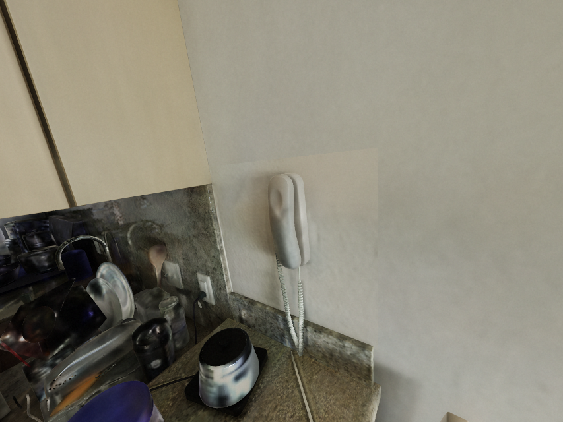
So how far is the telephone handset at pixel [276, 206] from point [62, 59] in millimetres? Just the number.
456
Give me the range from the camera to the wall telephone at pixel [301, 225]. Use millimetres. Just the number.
452
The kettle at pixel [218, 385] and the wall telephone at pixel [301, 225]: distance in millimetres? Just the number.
375
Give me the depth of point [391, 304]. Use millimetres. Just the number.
401
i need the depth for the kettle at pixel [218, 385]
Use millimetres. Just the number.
446
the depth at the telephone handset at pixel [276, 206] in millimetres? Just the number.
433
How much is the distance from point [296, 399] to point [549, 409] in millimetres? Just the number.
424
